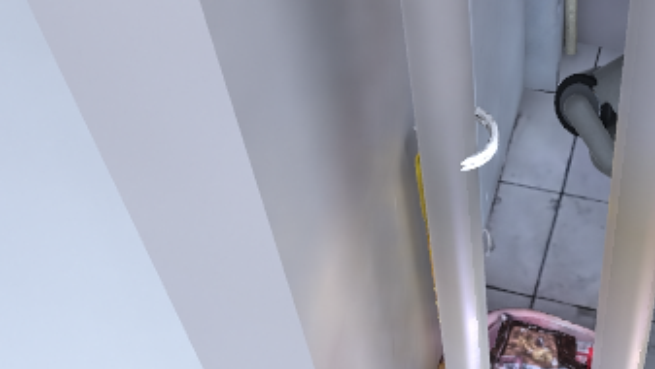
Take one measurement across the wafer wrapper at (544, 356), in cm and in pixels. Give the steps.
True size ≈ 14.8 cm
Endpoints: (493, 345), (584, 365)
Apparent size = sqrt((584 - 493)^2 + (365 - 345)^2) = 93 px
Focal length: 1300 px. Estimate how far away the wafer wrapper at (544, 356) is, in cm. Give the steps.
Distance from the camera = focal length * true size / apparent size = 1300 * 14.8 / 93 = 206.9 cm
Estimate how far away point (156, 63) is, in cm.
87.2
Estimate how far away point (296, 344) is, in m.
1.206
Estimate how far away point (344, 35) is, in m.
1.134
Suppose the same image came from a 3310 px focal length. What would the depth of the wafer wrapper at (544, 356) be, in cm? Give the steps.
Distance from the camera = focal length * true size / apparent size = 3310 * 14.8 / 93 = 526.8 cm
